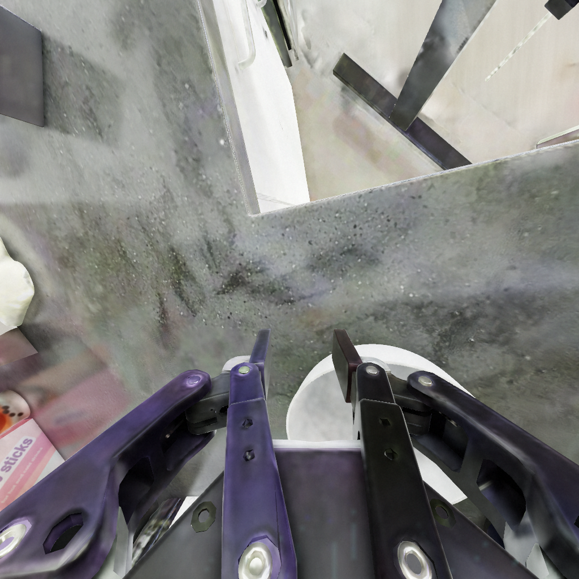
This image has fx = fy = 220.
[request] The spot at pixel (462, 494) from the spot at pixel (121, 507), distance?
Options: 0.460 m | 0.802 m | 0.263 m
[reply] 0.263 m
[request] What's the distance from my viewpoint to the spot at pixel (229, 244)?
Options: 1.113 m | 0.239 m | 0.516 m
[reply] 0.239 m
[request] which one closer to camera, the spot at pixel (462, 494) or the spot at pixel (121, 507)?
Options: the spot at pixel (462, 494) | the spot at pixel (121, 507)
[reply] the spot at pixel (121, 507)
